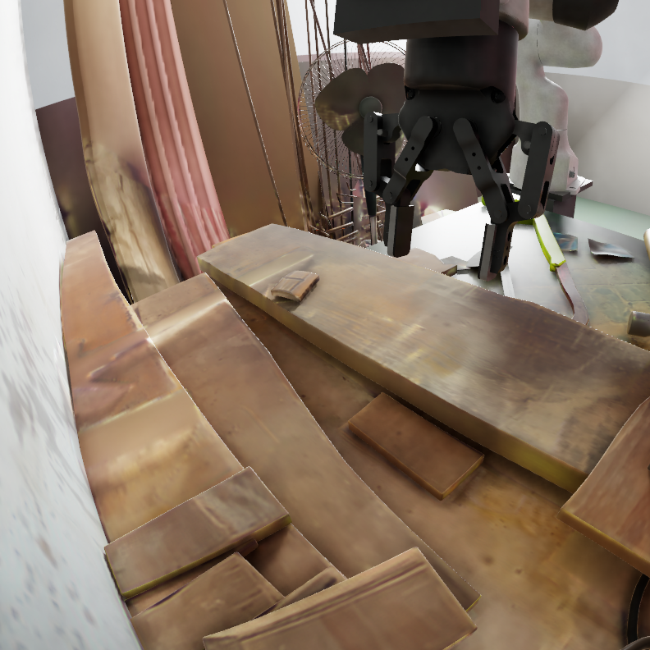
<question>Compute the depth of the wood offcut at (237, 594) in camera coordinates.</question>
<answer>Roughly 15.7 cm</answer>
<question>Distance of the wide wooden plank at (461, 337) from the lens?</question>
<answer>Roughly 30.9 cm</answer>
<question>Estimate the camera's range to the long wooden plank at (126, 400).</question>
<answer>Roughly 30.9 cm</answer>
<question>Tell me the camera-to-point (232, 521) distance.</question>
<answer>Roughly 19.3 cm</answer>
